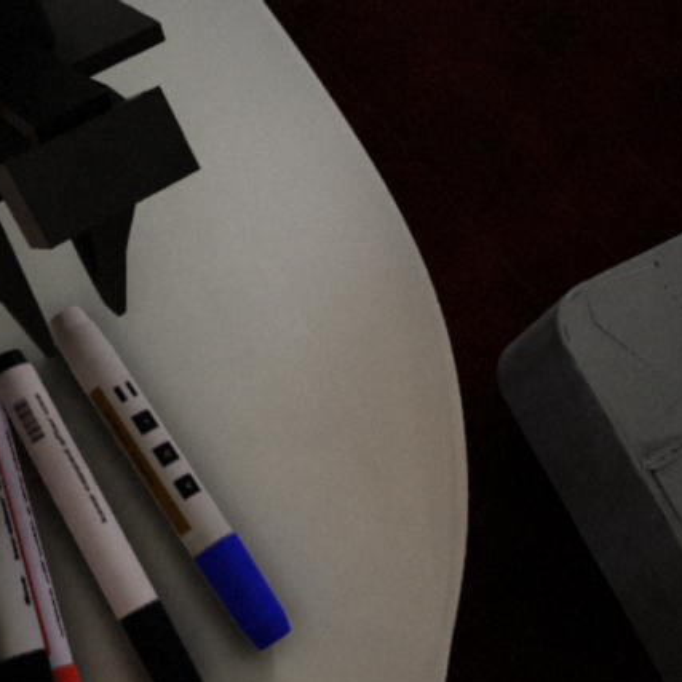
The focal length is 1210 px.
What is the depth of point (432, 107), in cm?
152.3
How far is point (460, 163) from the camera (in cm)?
151.0
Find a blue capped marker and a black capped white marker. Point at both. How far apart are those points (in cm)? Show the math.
Blue capped marker: pixel (120, 417), depth: about 43.8 cm
Black capped white marker: pixel (40, 424), depth: about 43.2 cm
Gap across the image: about 2.8 cm
Depth gap = 43.8 - 43.2 = 0.6 cm
Straight-line distance = sqrt(gap across the image^2 + depth gap^2) = sqrt(2.8^2 + 0.6^2) = 2.9 cm
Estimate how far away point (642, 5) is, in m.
1.628
